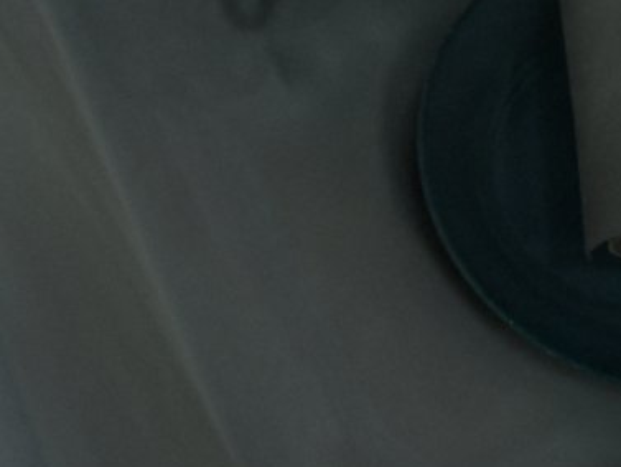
does point (38, 58) exceed 10 centimetres in distance from the camera Yes
Which of point (335, 443) and point (28, 226) is at the front, depth-wise? Tell me briefly. Point (28, 226) is in front.
What is the depth value of point (406, 99)? Tell me briefly. Maybe 32.6 centimetres.
Need depth of point (481, 233) from the camera. Tell me briefly. Approximately 30.9 centimetres.
the depth at point (585, 434)? Tell me briefly. 30.5 centimetres or so.
